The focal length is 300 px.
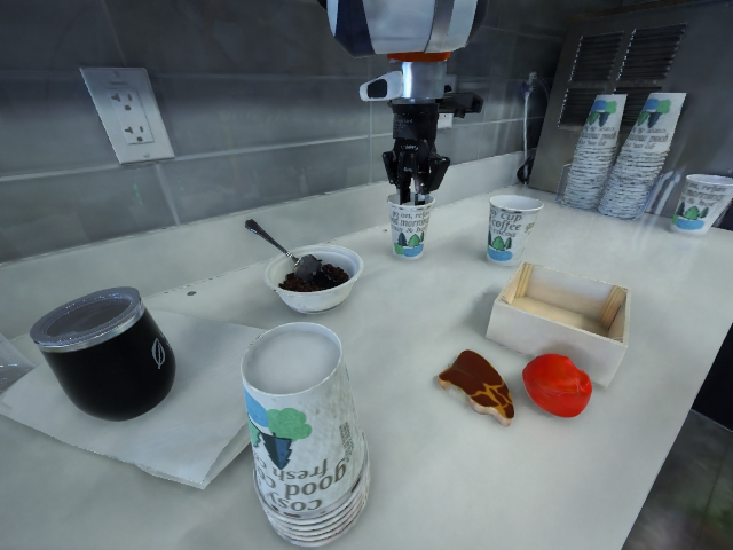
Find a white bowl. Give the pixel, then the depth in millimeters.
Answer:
(353, 265), 501 millimeters

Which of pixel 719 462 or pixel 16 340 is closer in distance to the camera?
pixel 16 340

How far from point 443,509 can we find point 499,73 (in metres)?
0.983

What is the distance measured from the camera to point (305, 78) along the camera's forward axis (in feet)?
1.757

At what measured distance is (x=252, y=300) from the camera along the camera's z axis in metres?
0.498

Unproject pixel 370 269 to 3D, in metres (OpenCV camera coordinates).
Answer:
(0.008, -0.010, 0.577)

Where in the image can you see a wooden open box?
(569, 322)

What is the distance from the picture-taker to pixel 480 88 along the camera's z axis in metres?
0.805

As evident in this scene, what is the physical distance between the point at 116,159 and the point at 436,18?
0.455 m

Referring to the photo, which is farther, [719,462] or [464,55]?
[719,462]

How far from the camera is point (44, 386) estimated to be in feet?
1.103

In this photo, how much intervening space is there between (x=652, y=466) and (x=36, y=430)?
0.590m

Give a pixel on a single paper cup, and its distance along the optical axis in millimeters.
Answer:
[690, 210], 660 millimeters

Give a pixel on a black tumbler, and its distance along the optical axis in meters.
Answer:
(113,383), 0.274 meters

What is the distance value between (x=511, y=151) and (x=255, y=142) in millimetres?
843

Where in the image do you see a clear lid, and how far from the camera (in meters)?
[102, 313], 0.285 meters

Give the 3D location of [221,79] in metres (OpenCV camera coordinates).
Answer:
(-0.221, -0.298, 0.465)

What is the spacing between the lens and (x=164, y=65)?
42.0cm

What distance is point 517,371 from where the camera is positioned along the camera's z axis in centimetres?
36.2

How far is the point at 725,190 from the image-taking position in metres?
0.612

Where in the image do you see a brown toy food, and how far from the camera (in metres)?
(466, 378), 0.339 metres

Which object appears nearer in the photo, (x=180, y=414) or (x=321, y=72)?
(x=180, y=414)

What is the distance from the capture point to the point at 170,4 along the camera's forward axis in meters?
0.400
